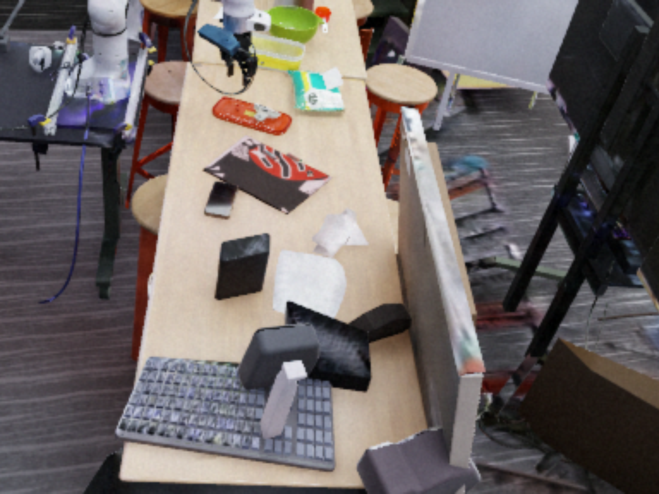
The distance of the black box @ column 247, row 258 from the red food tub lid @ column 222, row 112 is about 0.76 meters.
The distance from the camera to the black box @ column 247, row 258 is 1.64 meters.
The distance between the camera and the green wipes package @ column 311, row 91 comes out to 2.35 meters.
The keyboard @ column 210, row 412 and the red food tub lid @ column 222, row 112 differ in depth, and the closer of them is the keyboard.
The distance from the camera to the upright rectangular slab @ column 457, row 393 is 1.19 meters.
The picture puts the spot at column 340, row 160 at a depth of 2.19 meters.
